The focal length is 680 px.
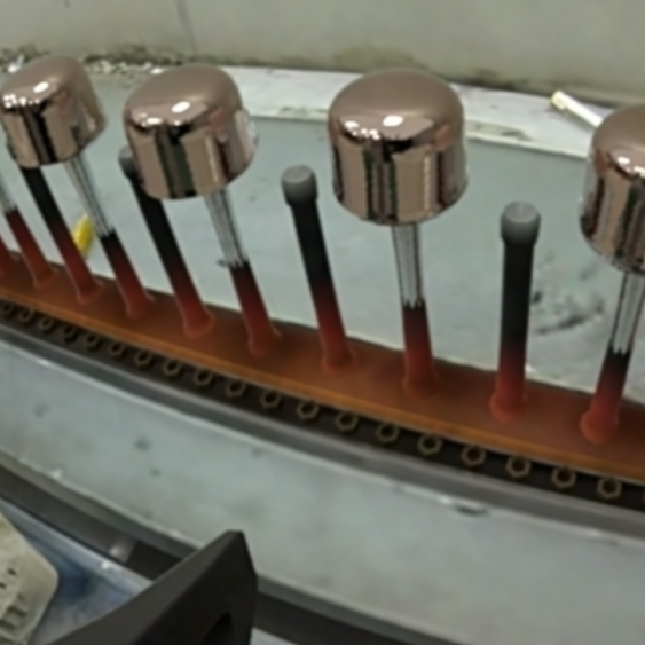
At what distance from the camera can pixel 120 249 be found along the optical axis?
41.5cm

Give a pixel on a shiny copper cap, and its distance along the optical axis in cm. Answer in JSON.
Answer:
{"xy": [403, 130], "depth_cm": 22.5}

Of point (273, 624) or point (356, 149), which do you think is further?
point (273, 624)

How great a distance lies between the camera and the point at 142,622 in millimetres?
80

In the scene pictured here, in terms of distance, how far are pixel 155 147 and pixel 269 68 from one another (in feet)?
1.703

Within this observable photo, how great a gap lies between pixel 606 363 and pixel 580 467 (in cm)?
7.1

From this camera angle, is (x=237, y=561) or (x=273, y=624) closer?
(x=237, y=561)

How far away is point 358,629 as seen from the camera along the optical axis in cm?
47.8

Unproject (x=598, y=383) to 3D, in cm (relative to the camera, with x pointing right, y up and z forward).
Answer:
(13.2, -3.0, 30.5)

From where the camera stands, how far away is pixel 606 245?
22.0 centimetres

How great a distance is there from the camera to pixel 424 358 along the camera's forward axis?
0.347m

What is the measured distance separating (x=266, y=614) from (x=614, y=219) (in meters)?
0.417

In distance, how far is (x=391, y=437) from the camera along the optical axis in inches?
14.77

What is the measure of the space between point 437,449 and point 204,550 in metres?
0.274

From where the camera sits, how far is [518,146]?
561mm

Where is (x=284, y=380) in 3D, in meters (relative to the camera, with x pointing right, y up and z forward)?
(-0.023, -0.034, 0.398)

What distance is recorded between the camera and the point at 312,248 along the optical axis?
0.321 meters

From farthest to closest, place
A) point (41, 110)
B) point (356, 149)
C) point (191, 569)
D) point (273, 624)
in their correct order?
point (273, 624) > point (41, 110) > point (356, 149) > point (191, 569)
